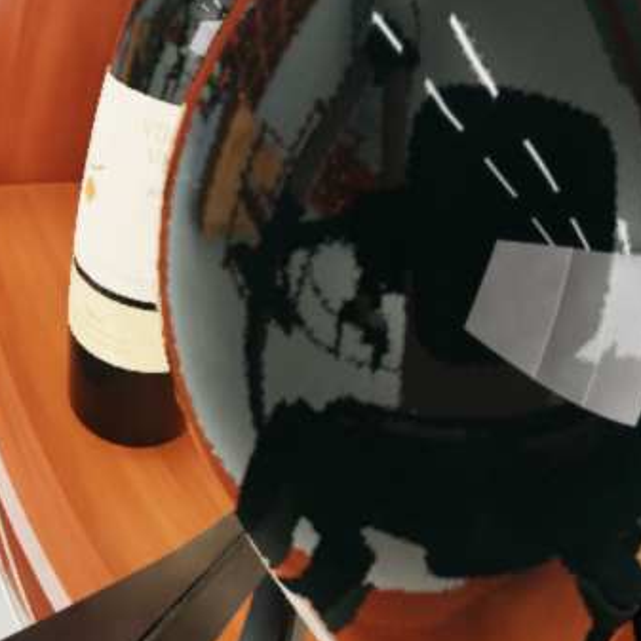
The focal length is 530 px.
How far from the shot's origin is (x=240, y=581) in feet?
0.231

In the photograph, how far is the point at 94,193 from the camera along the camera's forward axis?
0.604 feet

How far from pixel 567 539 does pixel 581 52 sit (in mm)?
31

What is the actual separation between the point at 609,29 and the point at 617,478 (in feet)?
0.091

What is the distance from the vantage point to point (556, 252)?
2.4cm

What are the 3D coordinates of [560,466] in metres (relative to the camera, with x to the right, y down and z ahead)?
(0.014, 0.009, 0.028)

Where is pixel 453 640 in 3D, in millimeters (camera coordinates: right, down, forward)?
(11, 31, 44)

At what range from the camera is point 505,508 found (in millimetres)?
30

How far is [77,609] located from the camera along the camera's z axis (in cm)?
5.5

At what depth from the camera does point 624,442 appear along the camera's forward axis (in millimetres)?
28

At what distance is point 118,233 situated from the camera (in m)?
0.185

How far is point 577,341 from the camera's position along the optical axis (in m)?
0.025

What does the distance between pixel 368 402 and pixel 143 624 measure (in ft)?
0.147

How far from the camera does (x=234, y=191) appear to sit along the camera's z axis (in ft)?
0.104

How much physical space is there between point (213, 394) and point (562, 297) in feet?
0.082

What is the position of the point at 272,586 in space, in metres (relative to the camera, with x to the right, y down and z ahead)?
(-0.011, 0.049, 0.090)
